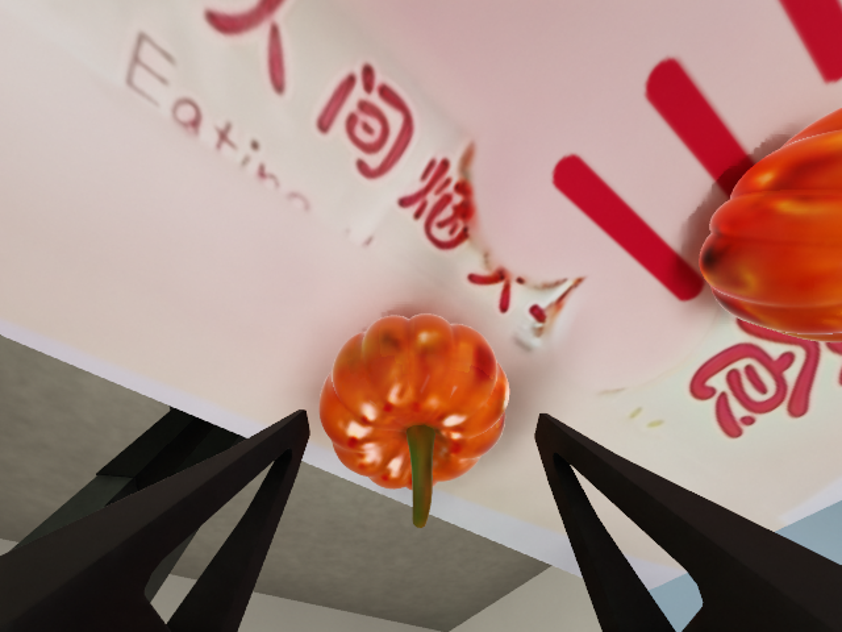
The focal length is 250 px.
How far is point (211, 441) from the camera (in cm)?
42.9
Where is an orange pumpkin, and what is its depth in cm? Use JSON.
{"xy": [388, 393], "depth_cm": 8.8}
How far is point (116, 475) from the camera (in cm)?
35.9
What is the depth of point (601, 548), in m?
0.076
